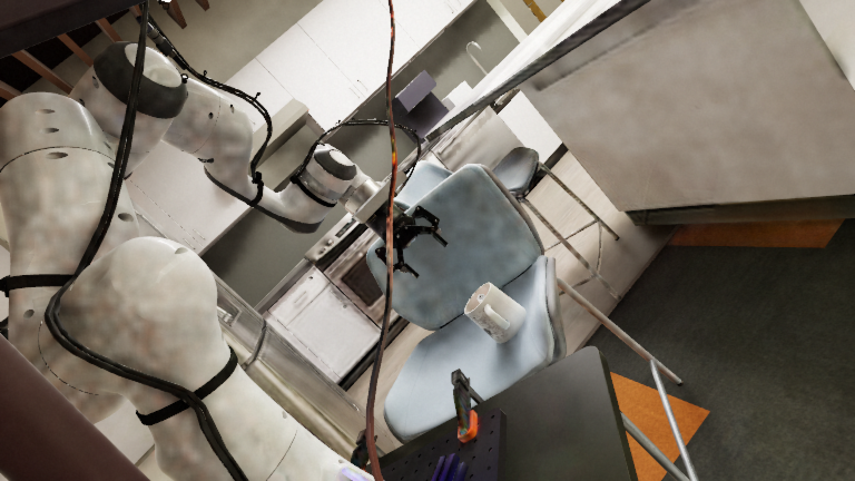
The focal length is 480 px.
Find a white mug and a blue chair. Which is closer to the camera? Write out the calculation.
White mug: at (510, 318), depth ≈ 102.6 cm
Blue chair: at (518, 172), depth ≈ 205.9 cm
Comparison: 102.6 < 205.9
Answer: white mug
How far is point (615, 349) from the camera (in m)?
1.738
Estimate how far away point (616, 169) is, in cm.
204.5
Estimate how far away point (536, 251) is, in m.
1.241
